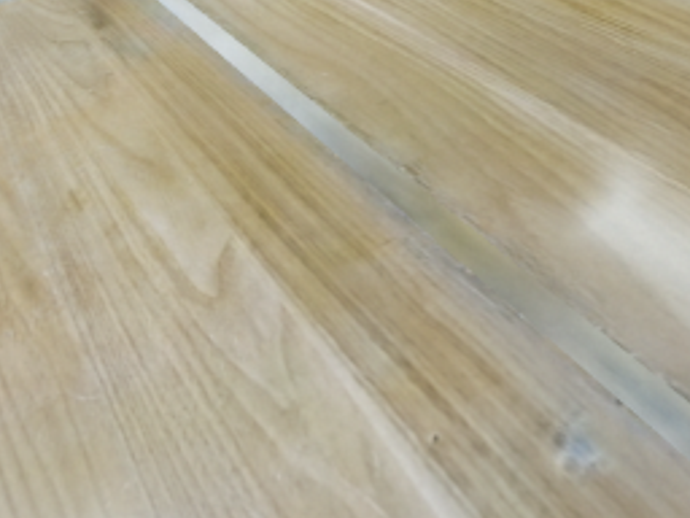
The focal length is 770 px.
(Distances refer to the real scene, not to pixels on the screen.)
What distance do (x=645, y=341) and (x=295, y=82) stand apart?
266 mm

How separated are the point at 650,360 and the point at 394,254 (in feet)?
0.363

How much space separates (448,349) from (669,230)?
108 mm

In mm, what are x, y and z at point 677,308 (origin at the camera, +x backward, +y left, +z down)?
(-283, -122, 18)

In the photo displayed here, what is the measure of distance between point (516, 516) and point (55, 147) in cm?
33.7

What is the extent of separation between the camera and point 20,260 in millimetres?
369

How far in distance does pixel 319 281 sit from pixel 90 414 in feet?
0.339

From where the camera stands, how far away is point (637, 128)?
0.370m

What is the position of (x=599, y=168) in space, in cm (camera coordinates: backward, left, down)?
(-35.2, -11.7, -4.2)

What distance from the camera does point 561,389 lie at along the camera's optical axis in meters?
0.265

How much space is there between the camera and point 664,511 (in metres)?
0.228

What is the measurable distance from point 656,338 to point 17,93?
1.400 ft

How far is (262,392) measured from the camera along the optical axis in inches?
11.21

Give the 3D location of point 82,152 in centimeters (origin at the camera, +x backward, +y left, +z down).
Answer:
(-43.6, 15.0, -6.1)

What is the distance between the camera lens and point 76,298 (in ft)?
1.120

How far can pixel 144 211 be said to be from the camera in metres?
0.383

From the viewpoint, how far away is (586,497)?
0.235 meters

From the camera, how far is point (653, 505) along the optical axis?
0.230 m
